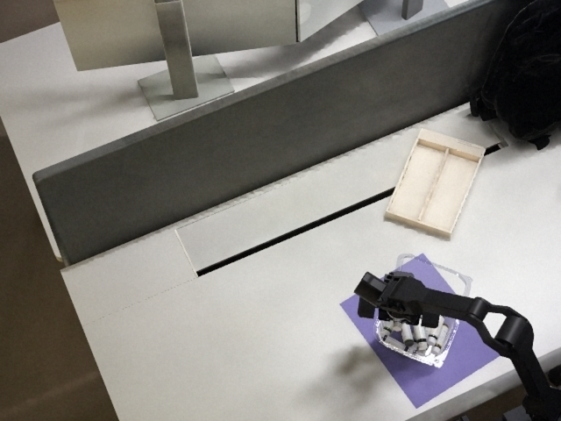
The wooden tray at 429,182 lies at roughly 2.68m from the camera.
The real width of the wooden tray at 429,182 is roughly 0.18m.
